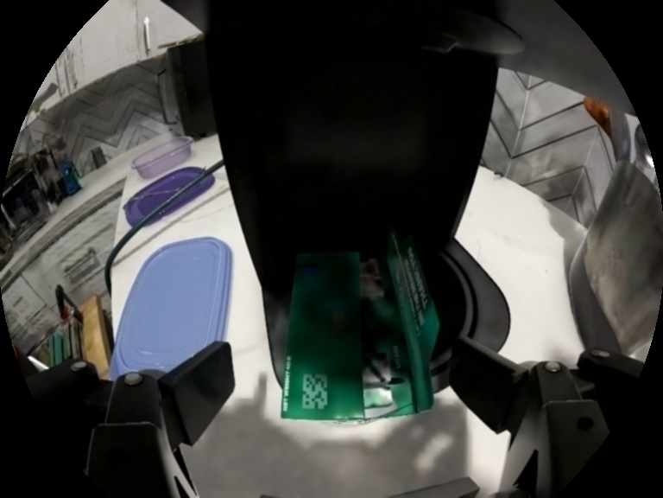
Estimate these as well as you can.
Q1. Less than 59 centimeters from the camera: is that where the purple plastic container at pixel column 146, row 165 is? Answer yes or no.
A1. Yes

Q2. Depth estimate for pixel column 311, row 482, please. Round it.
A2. About 8 centimeters from the camera.

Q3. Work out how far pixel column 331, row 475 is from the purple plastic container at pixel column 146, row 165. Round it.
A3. They're about 57 centimeters apart.

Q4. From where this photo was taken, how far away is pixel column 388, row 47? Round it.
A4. That's 9 centimeters.

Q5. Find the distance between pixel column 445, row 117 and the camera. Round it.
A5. Approximately 11 centimeters.

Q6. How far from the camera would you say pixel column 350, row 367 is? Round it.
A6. Somewhere near 8 centimeters.

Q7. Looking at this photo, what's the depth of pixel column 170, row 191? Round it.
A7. 32 centimeters.

